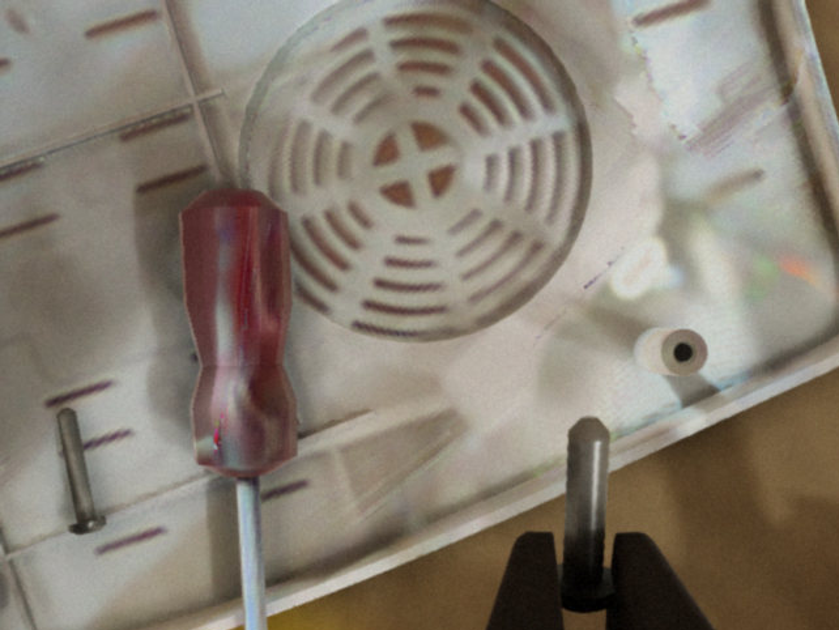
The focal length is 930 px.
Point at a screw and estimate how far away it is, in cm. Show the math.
Pixel: (587, 569)
Opposite edges: (580, 418), (587, 612)
Span in pixels = √((587 - 580)² + (612 - 418)²) = 194 px
Actual span ≈ 1.8 cm
Depth = focal length × actual span / span in pixels = 930 × 1.8 / 194 = 8.6 cm
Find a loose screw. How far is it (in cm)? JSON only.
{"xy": [84, 493], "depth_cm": 19.3}
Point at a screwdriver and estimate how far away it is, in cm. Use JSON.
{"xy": [233, 248], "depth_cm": 17.5}
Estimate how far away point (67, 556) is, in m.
0.198
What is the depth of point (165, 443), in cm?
19.7
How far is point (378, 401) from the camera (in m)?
0.197
